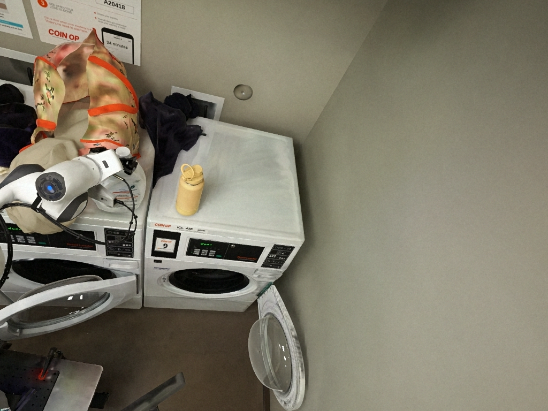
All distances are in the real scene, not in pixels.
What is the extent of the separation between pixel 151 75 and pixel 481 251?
1572mm

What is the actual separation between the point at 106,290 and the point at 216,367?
3.287 ft

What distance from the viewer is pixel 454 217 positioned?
873mm

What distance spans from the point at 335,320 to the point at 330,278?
19.1cm

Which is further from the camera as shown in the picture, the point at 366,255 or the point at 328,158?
the point at 328,158

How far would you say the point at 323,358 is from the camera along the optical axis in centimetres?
143.1

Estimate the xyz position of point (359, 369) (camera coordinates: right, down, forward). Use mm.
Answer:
(323, 621, 1175)

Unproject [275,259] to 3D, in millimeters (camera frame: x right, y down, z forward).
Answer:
(6, 261, 1506)

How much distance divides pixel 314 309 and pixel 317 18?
136.9 cm

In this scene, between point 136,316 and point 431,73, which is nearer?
point 431,73

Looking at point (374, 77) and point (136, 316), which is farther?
point (136, 316)

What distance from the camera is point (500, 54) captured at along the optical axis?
80.8 centimetres

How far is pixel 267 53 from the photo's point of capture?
59.16 inches

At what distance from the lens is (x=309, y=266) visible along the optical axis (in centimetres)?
170.1

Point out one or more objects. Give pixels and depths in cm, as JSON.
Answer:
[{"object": "open washer door", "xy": [281, 363], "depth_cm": 150.4}, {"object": "dark clothing", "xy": [155, 122], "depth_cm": 136.4}, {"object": "yellow water bottle", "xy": [190, 195], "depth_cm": 116.7}]

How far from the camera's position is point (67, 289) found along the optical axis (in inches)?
50.93

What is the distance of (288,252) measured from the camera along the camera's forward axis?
58.10 inches

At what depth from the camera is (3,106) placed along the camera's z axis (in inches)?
44.93
